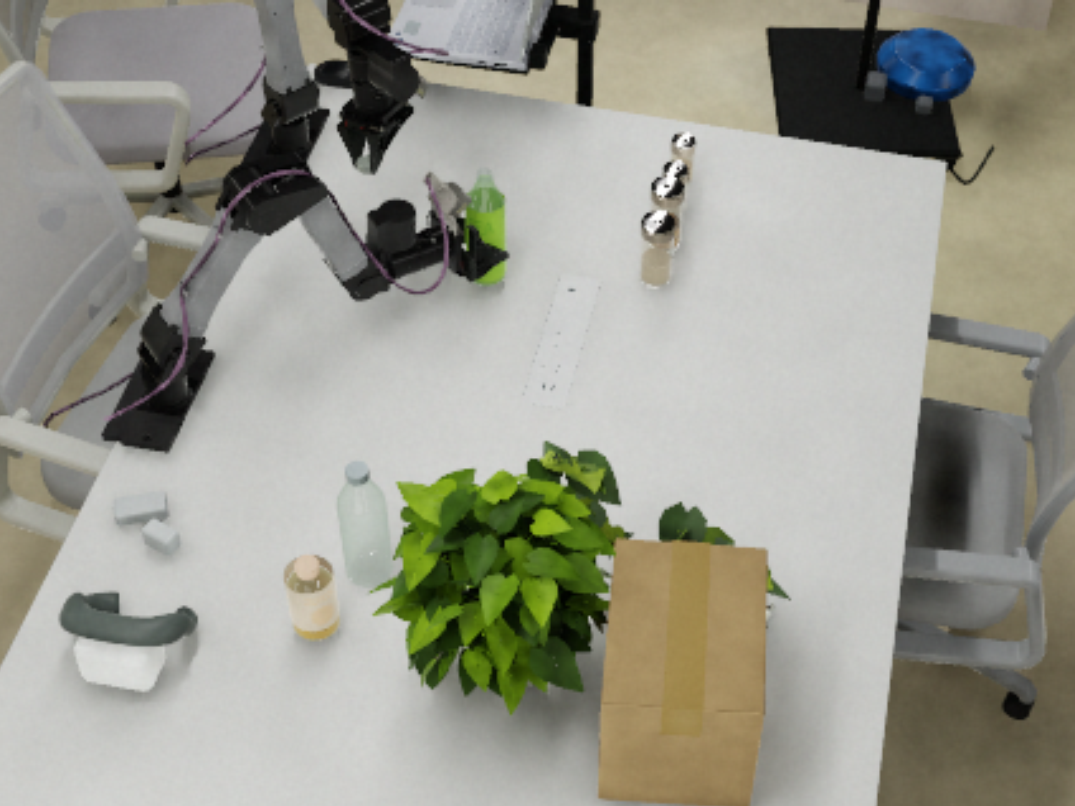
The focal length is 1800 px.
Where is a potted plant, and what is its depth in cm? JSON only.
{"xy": [508, 571], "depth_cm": 224.9}
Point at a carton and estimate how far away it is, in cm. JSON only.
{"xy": [668, 614], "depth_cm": 227.0}
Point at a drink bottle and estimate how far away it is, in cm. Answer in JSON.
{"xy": [320, 617], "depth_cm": 244.4}
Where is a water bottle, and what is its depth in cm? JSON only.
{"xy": [356, 523], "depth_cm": 243.5}
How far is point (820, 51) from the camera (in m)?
4.56
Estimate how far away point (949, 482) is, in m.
3.10
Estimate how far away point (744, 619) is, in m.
2.27
